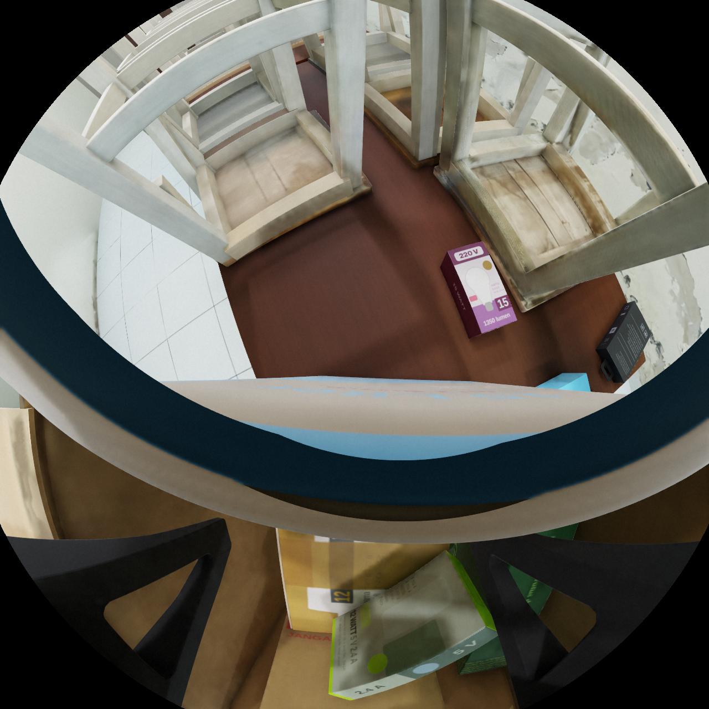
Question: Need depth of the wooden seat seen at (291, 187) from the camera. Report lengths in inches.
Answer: 18 inches

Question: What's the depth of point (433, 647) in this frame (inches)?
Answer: 3 inches

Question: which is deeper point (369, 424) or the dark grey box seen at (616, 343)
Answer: the dark grey box seen at (616, 343)

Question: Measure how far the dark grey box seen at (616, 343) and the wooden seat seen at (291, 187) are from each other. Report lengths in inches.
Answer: 28 inches

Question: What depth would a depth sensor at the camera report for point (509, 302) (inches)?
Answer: 14 inches

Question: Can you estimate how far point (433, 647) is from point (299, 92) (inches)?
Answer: 32 inches

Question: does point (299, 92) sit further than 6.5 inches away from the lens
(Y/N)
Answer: Y

